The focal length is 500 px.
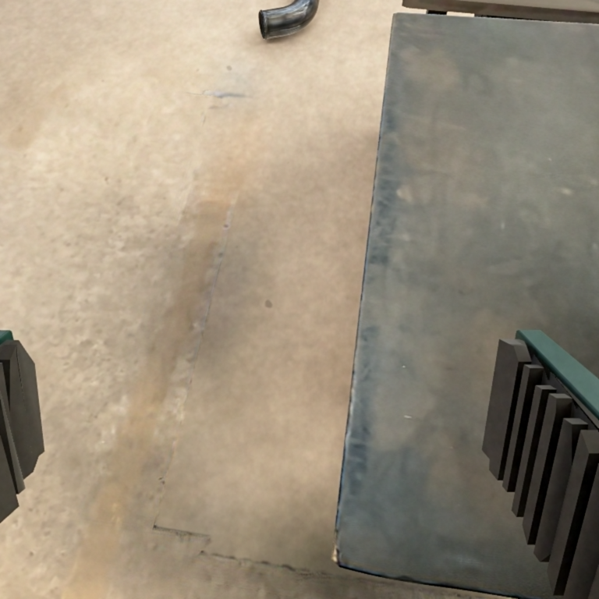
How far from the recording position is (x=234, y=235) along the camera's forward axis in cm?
157.6

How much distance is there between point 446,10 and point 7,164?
1.628 meters

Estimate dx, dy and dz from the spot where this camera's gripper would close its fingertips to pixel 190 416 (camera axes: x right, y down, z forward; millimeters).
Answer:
(-283, 295, 1239)

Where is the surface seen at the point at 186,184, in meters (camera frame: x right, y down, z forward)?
(-0.379, -0.385, 1.670)

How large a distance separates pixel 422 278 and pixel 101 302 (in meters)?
1.253

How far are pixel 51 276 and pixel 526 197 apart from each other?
1.431 meters

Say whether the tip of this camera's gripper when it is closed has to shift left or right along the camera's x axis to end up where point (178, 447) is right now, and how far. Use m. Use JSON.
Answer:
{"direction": "left", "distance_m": 0.308}

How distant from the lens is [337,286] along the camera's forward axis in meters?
1.489

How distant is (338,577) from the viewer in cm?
115.7

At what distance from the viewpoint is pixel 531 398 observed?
0.243 feet

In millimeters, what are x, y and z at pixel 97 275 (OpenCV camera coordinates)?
(-615, -73, 1525)

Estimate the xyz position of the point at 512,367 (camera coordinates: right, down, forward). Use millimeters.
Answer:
(34, 11, 79)

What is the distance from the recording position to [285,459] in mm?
1273

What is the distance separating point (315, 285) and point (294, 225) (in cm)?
22.8

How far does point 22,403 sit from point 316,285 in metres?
1.415

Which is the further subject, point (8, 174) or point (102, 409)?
point (8, 174)

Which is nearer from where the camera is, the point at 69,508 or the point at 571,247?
the point at 571,247

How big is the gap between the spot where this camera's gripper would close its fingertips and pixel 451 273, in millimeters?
385

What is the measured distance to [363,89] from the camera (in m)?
1.849

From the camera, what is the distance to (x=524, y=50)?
566mm

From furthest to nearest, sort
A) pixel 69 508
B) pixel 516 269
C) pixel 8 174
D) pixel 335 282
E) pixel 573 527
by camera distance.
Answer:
pixel 8 174 → pixel 335 282 → pixel 69 508 → pixel 516 269 → pixel 573 527

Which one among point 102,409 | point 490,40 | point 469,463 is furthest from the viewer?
point 102,409

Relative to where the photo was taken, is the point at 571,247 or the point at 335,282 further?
the point at 335,282

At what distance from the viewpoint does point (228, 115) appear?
5.915 ft

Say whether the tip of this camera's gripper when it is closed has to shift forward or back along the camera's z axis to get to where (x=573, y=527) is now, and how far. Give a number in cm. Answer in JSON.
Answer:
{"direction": "back", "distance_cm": 2.7}

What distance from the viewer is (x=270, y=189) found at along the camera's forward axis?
1653 millimetres

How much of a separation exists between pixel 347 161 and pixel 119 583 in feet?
4.537
